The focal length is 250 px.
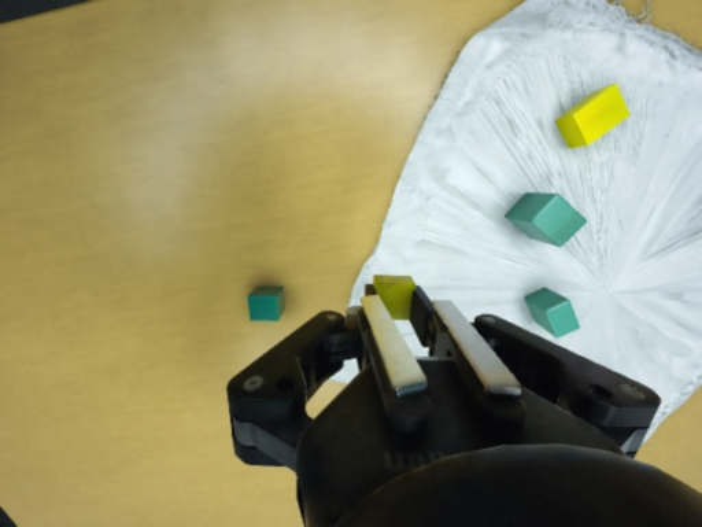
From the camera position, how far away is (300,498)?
6.4 cm

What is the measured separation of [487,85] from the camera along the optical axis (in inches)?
8.49

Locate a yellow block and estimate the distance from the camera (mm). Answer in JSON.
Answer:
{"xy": [582, 118], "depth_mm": 203}

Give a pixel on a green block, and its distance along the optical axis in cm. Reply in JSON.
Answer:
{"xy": [554, 225], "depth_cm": 20.8}

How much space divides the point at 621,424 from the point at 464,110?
0.765ft

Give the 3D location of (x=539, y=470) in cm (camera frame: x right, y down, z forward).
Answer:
(2.4, 2.7, 3.3)

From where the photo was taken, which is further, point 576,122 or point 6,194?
point 6,194

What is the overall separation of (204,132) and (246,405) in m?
0.250

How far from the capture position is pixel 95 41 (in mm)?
214

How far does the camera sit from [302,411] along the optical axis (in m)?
0.076

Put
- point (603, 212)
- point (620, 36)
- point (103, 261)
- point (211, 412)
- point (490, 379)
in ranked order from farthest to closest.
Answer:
point (211, 412), point (103, 261), point (603, 212), point (620, 36), point (490, 379)

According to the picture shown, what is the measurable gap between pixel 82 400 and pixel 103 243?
0.224m

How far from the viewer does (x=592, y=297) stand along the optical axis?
270 mm

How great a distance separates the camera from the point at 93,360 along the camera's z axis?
0.308 m

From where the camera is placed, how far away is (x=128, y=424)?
1.107 feet

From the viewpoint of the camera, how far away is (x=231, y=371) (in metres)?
0.309

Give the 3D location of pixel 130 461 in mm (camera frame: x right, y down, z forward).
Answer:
(-311, 280, 357)

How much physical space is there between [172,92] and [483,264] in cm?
33.4

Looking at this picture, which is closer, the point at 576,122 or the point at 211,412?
the point at 576,122
